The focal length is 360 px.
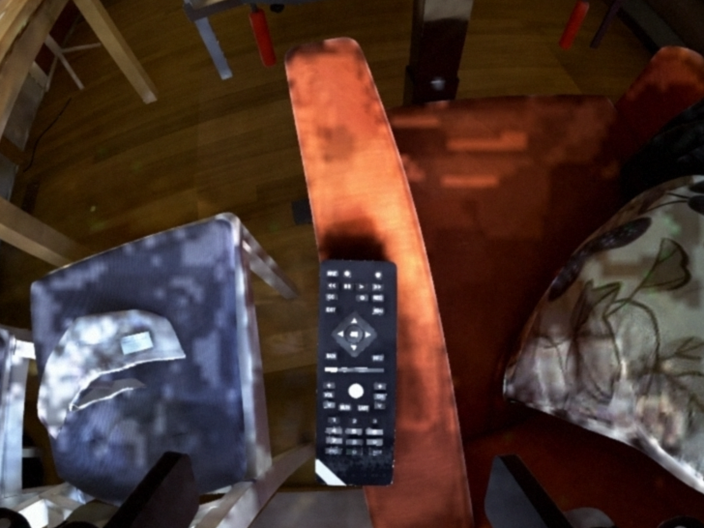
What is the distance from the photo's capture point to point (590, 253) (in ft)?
1.041

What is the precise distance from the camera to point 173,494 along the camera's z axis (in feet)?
0.239

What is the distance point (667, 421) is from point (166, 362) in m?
0.530

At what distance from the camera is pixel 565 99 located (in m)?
0.569

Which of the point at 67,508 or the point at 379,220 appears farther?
the point at 67,508

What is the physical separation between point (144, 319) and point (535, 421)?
525 millimetres

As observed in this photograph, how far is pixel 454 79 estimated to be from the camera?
0.536 meters

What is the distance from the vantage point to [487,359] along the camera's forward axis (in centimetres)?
43.4

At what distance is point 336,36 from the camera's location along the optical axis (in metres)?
1.299

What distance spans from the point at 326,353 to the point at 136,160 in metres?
1.287

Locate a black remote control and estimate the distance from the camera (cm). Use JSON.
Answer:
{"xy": [368, 415], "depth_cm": 22.9}

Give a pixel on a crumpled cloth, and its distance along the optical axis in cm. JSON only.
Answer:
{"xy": [81, 359], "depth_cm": 35.4}

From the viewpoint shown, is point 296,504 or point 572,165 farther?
point 296,504

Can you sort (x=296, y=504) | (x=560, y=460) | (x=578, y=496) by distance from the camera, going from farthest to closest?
(x=296, y=504), (x=560, y=460), (x=578, y=496)

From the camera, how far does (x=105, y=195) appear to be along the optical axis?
1.112 meters

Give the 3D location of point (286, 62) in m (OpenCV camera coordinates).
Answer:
(-0.070, -0.220, 0.349)

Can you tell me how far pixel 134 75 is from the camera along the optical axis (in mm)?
1082

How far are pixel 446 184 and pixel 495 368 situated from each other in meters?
0.268

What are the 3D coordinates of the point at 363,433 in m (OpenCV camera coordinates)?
(0.008, 0.114, 0.226)
